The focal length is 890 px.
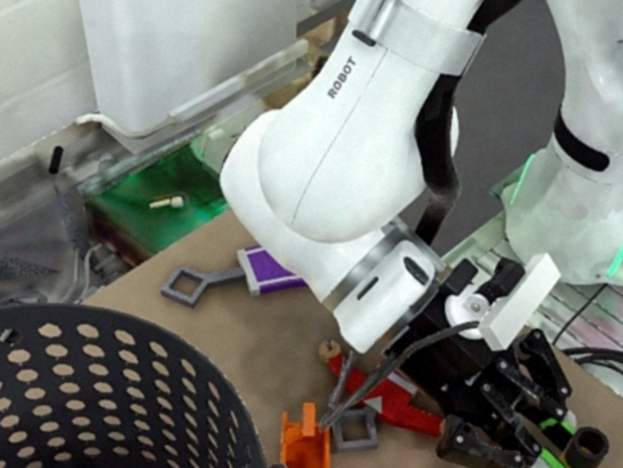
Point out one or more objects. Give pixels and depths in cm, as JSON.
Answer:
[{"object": "purple legs", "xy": [266, 267], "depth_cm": 79.8}, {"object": "bucket", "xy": [304, 458], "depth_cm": 68.2}]

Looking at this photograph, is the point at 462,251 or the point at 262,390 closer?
the point at 262,390

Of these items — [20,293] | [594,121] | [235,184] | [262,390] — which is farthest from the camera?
[20,293]

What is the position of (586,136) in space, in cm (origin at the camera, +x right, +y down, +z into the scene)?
(26.8, -9.5, 86.4)

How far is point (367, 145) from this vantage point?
515mm

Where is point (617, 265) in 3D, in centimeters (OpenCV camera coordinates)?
(33.7, 3.4, 97.1)

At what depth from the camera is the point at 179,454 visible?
60.8 cm

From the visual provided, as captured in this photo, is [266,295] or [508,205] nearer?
[266,295]

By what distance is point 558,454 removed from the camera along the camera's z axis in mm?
697

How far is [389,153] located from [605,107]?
394 millimetres

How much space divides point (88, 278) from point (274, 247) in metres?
1.278

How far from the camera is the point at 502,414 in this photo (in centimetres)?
64.0

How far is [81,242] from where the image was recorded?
196.5cm

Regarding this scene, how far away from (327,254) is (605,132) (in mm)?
356

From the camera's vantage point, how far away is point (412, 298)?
0.587 meters

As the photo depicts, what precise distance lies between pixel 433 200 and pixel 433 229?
51 mm

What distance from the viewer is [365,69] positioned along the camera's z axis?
50.6cm

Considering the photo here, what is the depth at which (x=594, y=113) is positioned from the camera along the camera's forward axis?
0.843m
